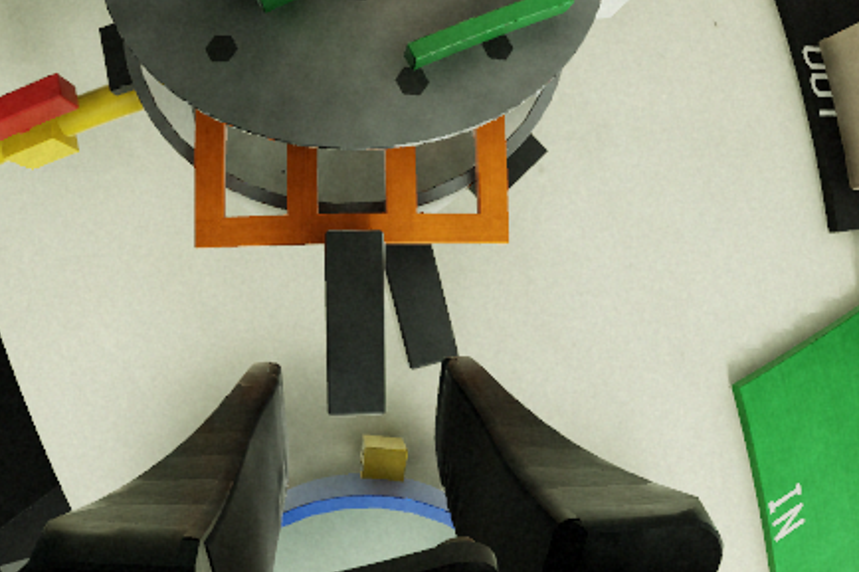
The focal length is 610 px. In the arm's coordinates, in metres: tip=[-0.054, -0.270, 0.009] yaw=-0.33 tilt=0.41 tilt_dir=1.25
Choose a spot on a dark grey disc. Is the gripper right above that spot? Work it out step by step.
Dark grey disc: at (424, 64)
Going straight down, the gripper lands at: (357, 381)
Error right in the image: about 0.014 m
Error up in the image: about 0.066 m
Image right, in the arm's axes = (cos(yaw), sin(yaw)) = (cos(-0.33), sin(-0.33)) = (0.946, -0.324)
Image up, in the arm's axes = (-sin(yaw), cos(yaw)) = (0.324, 0.946)
Move = error right * image right + error up * image up = 0.014 * (0.946, -0.324) + 0.066 * (0.324, 0.946) = (0.035, 0.058) m
New position = tip + move = (-0.054, -0.270) + (0.035, 0.058) = (-0.019, -0.212) m
Distance to move = sqrt(0.035^2 + 0.058^2) = 0.068 m
Lined up (within 0.02 m)? 0.068 >= 0.02, so no
